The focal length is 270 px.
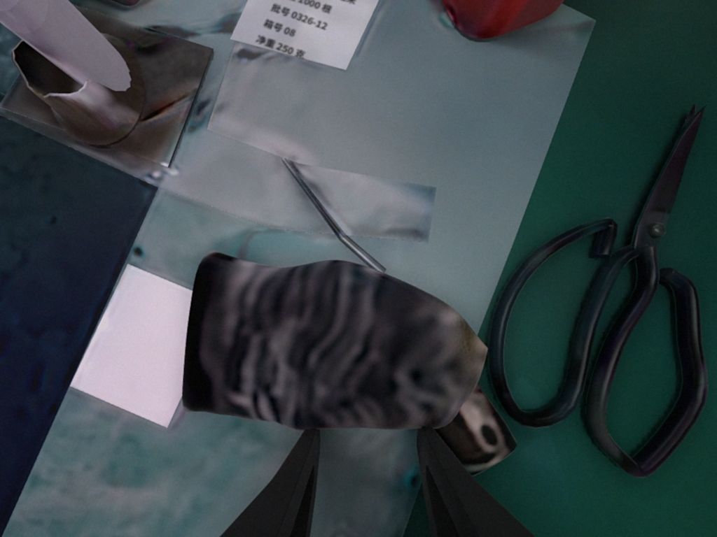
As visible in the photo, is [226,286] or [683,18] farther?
[683,18]

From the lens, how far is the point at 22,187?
127 millimetres

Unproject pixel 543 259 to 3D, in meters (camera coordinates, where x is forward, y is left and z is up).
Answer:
(0.118, -0.082, 0.004)

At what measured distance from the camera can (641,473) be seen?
0.360ft

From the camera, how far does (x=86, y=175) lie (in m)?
0.128

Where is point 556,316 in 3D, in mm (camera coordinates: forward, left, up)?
(124, -92, -22)

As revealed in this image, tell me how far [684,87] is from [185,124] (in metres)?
0.252

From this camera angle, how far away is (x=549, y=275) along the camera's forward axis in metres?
0.126

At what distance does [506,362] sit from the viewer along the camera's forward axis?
0.400 feet

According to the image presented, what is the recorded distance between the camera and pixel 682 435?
0.111 meters

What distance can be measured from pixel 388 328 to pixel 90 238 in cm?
14.4

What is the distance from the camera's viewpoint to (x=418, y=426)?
103 millimetres

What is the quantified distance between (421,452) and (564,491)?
7.2cm

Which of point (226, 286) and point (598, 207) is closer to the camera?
point (226, 286)

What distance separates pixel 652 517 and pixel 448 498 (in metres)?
0.119

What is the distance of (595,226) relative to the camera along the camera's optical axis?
0.393ft
